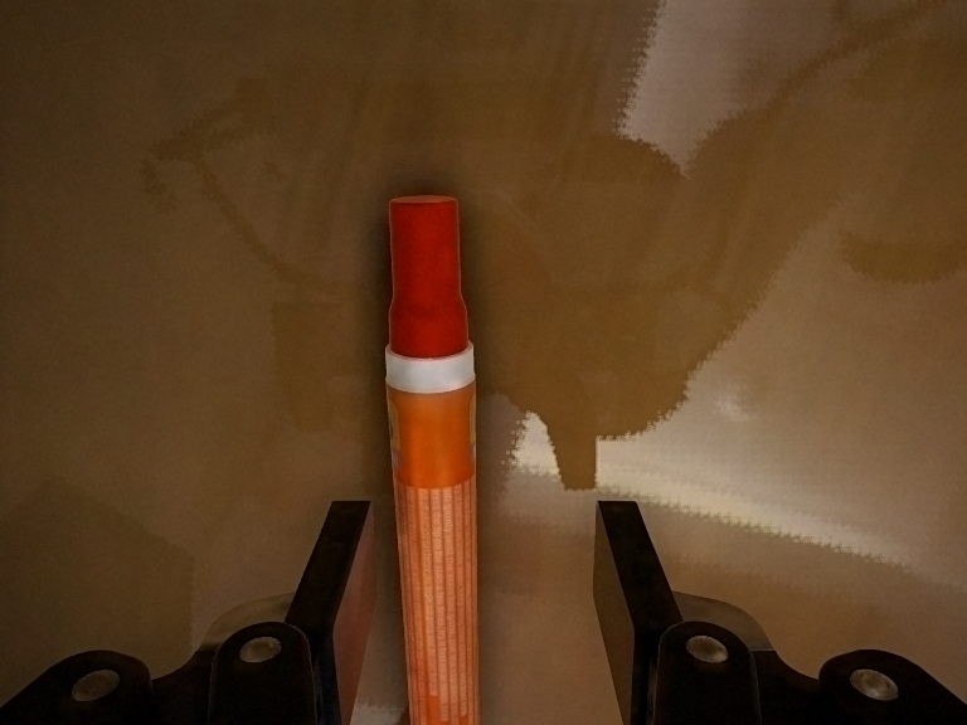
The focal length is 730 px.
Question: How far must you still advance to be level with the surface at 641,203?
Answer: Approx. 18 millimetres.

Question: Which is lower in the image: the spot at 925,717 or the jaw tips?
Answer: The spot at 925,717 is lower in the image.

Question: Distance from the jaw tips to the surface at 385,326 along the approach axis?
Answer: Around 17 millimetres to go.

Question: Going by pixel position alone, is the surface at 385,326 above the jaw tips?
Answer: Yes.

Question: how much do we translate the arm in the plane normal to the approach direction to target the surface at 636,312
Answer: Move 30 millimetres to the right and 41 millimetres up to align with the surface at 636,312.

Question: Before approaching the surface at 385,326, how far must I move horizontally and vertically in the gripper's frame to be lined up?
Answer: In the gripper's own frame, pointing the fingers straight at the surface at 385,326 calls for a shift of 20 millimetres to the left and 38 millimetres up.

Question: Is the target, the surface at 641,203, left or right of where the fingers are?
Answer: Easy: right.

